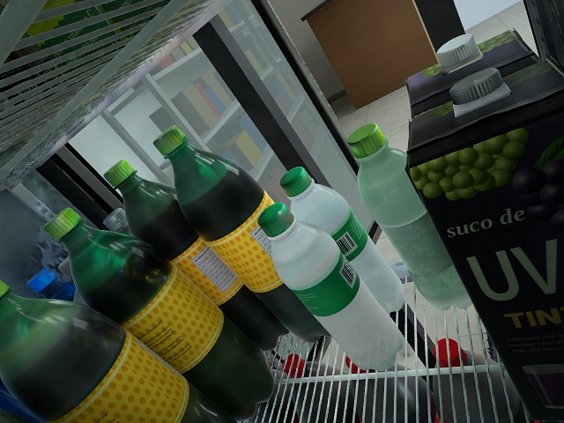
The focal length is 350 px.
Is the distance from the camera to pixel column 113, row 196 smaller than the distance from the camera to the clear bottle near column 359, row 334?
No.

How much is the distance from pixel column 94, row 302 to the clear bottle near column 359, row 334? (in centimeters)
25.9 centimeters.

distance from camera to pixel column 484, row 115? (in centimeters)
17.7 centimeters.

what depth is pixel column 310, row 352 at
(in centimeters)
94.5 centimeters.

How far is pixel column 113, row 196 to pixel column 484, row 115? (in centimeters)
60.6 centimeters.

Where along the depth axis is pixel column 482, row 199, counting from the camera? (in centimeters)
17.7 centimeters.

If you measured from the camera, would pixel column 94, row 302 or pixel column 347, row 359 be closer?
Pixel column 94, row 302.

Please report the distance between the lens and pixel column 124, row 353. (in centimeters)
30.9 centimeters.

